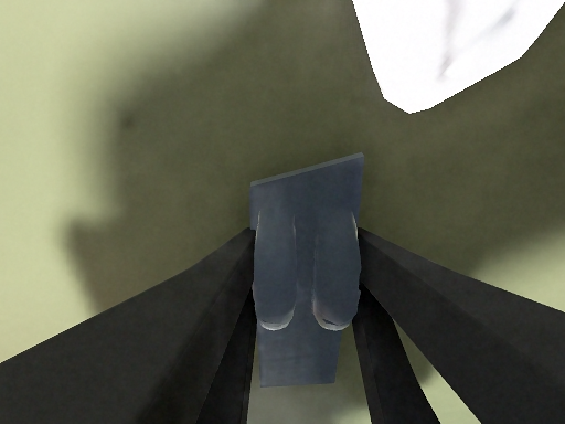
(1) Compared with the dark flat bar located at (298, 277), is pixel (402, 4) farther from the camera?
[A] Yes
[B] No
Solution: [B] No
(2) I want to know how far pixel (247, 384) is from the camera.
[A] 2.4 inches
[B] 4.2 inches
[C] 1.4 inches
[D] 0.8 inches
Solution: [A] 2.4 inches
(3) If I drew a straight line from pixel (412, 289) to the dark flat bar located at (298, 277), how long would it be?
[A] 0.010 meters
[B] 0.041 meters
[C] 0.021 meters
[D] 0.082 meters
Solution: [B] 0.041 meters
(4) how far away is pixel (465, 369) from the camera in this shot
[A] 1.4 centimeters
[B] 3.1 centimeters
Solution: [B] 3.1 centimeters
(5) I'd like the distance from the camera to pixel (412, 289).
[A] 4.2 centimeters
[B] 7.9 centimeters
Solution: [A] 4.2 centimeters
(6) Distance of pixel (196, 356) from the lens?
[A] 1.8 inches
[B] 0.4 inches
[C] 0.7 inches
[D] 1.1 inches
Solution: [D] 1.1 inches
